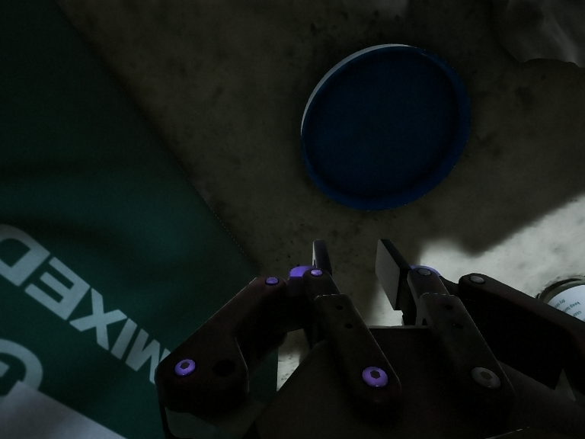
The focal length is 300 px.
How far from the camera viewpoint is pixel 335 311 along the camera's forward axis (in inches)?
3.64

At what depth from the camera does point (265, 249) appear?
24.3 cm

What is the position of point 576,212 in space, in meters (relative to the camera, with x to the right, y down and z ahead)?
(0.205, -0.005, 0.217)

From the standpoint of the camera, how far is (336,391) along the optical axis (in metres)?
0.07

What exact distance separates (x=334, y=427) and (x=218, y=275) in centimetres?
14.4

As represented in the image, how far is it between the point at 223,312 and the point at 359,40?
0.15 m

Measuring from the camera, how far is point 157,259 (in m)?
0.15

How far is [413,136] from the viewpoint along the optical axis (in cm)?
18.6

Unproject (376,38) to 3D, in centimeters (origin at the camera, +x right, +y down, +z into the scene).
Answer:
(4.5, -9.6, 15.9)

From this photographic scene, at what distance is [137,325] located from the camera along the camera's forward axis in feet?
0.42

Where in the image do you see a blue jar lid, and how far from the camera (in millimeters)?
[377, 158], 195 millimeters

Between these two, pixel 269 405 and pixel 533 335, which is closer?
pixel 269 405

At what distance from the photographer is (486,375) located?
0.07 meters

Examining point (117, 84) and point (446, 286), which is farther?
point (117, 84)

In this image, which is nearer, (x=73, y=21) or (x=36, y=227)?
(x=36, y=227)

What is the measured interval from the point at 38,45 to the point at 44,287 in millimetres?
109

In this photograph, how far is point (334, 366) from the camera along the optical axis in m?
0.08

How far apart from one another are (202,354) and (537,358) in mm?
112
